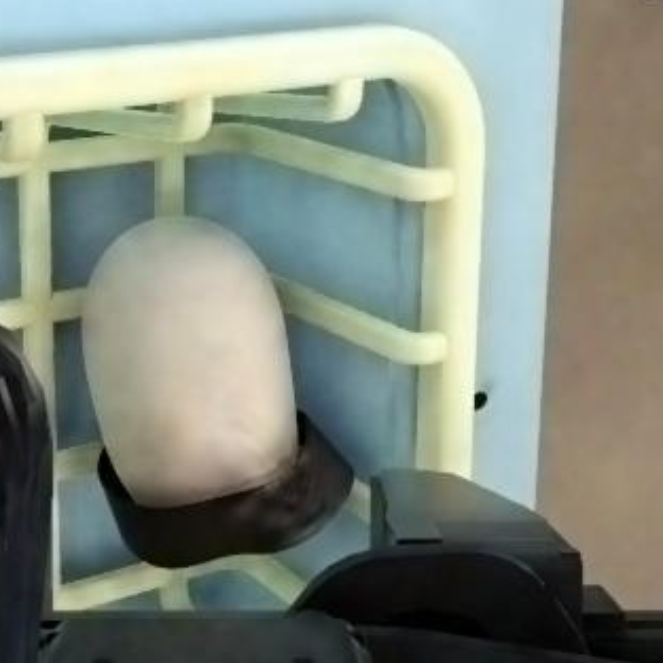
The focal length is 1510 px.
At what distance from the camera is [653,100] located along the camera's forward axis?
480 millimetres

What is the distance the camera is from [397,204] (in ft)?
0.777

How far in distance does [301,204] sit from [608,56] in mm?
234

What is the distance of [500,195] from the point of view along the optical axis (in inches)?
9.57

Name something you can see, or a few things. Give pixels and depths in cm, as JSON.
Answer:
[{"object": "yellow dish rack", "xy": [450, 185], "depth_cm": 22.7}]

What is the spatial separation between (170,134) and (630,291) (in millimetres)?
319

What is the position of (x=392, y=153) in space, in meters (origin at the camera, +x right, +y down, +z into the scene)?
(0.010, -0.028, 0.235)

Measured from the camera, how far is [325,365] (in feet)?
0.850

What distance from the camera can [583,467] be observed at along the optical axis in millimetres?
505

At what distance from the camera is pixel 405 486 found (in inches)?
7.12

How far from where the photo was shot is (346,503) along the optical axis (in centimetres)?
25.2

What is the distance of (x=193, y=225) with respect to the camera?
0.241m

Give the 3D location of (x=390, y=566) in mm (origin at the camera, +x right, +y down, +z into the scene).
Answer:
(5, 21, 139)

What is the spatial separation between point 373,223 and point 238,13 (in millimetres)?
49
